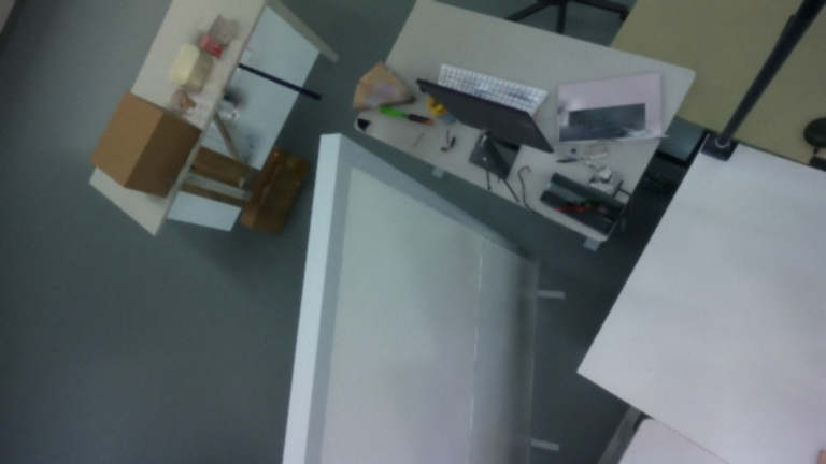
[request] Let me know the length of the dark rectangular box at (564, 198). (in meters)
[reply] It comes to about 0.24 m.
[request] Which one is less deep in the scene, the monitor at (489, 155) or the tan wedge at (386, 90)?
[reply] Going with the monitor.
[request] How wide must the gripper open to fit around the dark rectangular box at (564, 198) (meters)?
[reply] 0.11 m, roughly.
[request] The black rounded dome at (815, 133) to the scissors at (563, 161), how far (meters)?
[reply] approx 0.66 m
